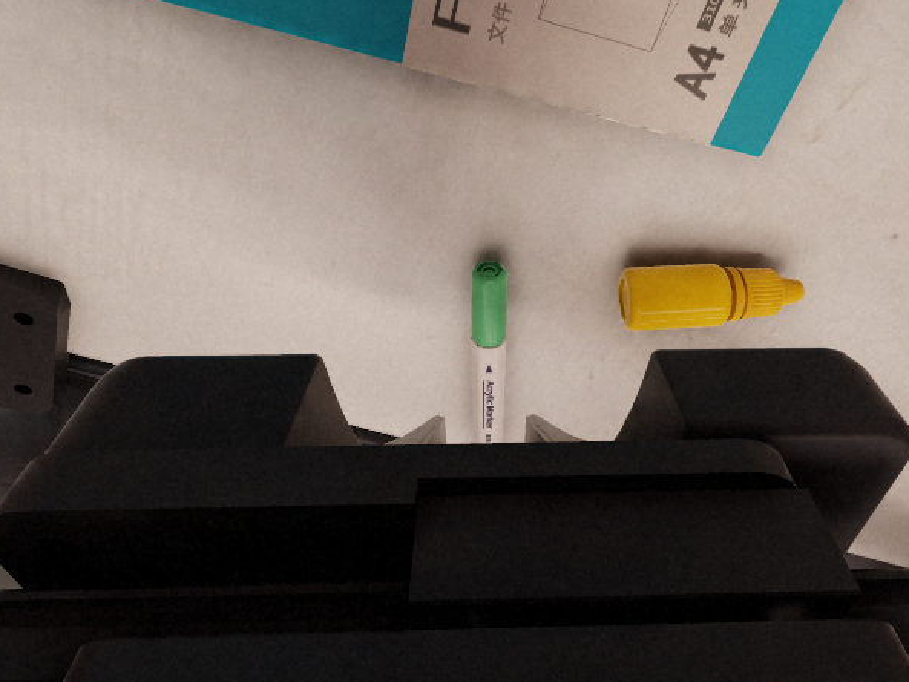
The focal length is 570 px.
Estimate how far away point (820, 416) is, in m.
0.048
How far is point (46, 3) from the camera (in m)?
0.142
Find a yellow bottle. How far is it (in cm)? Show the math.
Location: (685, 288)
Opposite edges: (619, 299), (752, 293)
Size in pixels = sqrt((752 - 619)**2 + (299 - 293)**2) = 133 px
Real size ~ 4.3 cm
Depth = focal length * real size / size in pixels = 570 * 4.3 / 133 = 18.4 cm
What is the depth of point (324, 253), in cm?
19.2
